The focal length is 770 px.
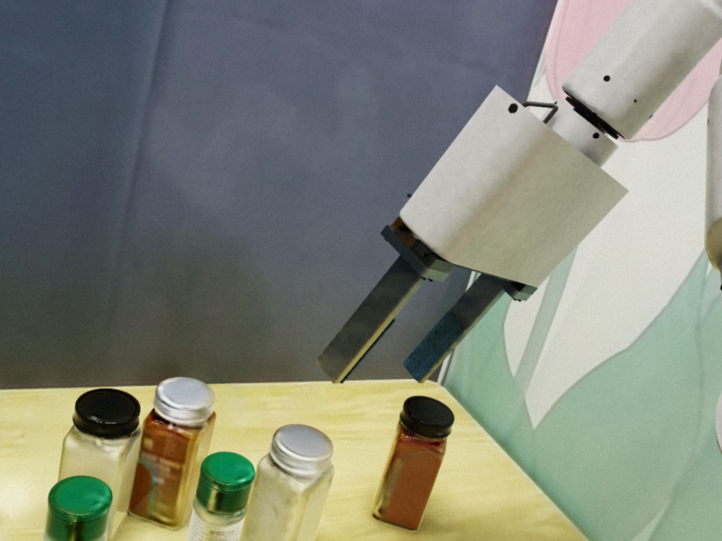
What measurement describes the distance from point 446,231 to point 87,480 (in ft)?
0.839

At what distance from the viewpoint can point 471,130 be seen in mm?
399

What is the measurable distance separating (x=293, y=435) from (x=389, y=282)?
0.518 feet

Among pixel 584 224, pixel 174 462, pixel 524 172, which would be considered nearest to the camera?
pixel 524 172

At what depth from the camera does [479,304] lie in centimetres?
52.7

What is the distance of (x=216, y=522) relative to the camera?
0.489m

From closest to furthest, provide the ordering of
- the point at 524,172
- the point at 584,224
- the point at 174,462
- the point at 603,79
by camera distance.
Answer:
the point at 524,172 < the point at 603,79 < the point at 584,224 < the point at 174,462

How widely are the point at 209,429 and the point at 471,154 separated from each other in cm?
29.7

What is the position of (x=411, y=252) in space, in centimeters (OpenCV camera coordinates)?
(2.7, -1.0, 41.4)

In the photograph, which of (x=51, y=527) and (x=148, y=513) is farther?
(x=148, y=513)

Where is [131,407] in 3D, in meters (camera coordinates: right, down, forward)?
(-0.155, 0.093, 0.518)

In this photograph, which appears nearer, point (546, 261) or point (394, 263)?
point (394, 263)

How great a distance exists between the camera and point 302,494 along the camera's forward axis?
1.696 ft

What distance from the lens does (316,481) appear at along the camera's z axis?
20.71 inches

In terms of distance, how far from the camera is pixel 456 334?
1.742 feet

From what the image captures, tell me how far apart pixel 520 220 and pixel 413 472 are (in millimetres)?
270

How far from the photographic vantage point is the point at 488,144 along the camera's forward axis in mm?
391

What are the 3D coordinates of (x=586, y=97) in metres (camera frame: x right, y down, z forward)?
(0.125, -0.096, 0.424)

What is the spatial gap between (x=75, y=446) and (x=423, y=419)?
0.255m

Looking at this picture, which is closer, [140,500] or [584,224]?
[584,224]

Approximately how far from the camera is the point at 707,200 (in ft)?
1.137

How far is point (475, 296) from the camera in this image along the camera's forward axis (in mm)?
529

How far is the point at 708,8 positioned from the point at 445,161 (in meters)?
0.160
